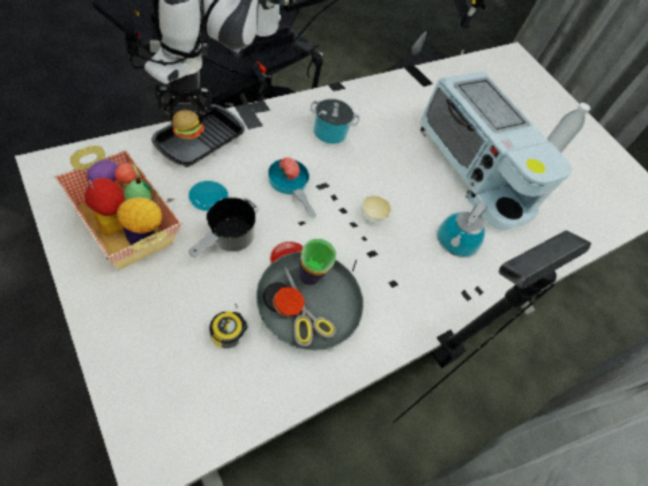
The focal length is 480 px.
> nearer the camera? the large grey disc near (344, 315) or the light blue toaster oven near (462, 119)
The large grey disc.
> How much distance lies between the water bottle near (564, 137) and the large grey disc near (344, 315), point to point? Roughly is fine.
3 feet.
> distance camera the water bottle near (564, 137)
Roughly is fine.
5 feet.
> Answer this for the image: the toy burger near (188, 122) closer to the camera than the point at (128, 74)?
Yes.
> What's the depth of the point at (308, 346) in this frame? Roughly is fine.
3 feet.
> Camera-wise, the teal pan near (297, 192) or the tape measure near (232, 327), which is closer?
The tape measure.
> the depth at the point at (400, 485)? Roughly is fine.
5 feet.
